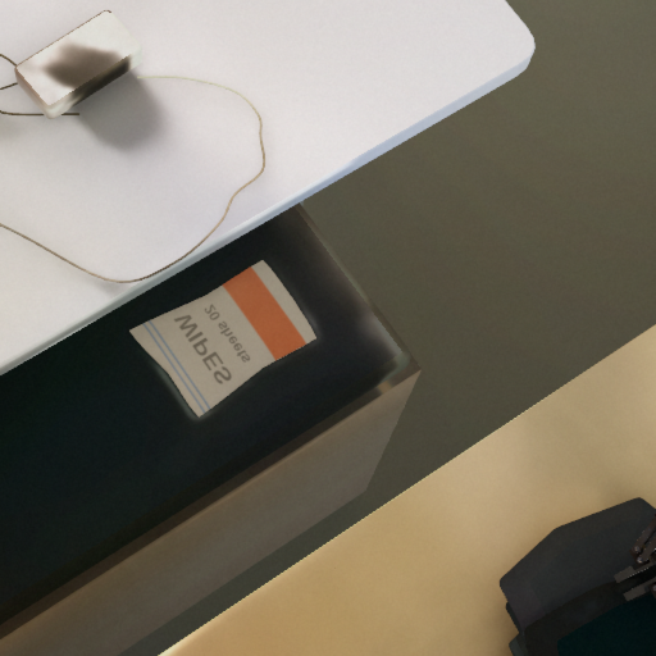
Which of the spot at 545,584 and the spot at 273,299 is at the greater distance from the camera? the spot at 273,299
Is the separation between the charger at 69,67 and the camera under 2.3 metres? yes
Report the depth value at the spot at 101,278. about 1.46 metres
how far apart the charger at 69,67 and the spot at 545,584 about 0.72 metres
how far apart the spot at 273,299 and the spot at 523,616 about 0.49 metres
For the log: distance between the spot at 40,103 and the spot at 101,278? about 0.20 metres
